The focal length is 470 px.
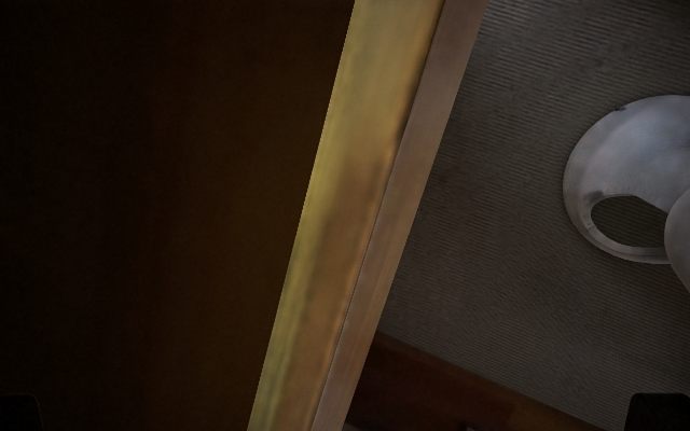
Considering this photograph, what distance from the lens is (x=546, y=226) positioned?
0.79 metres

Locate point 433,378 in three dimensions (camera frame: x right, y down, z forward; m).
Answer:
(0.175, 0.321, 0.932)

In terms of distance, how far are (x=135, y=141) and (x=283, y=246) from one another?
128 millimetres

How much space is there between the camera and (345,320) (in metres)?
0.11

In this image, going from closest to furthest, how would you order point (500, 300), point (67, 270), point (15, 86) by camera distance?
point (15, 86), point (67, 270), point (500, 300)

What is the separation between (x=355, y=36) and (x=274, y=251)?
0.808 ft

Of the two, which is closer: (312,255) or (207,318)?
(312,255)

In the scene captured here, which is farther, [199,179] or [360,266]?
[199,179]

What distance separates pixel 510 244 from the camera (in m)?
0.81

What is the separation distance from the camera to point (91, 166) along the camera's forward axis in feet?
1.15

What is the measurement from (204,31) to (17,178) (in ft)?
0.67

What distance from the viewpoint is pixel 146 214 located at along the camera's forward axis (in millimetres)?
348

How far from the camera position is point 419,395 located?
941 mm

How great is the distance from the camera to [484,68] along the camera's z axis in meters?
0.75

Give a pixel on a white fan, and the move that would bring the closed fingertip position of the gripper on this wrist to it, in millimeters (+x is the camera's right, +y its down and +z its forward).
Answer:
(599, 168), offset (359, -96, 583)

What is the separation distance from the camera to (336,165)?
100mm

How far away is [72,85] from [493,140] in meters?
0.62

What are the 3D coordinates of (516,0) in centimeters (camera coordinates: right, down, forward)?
(25.9, -32.4, 71.5)
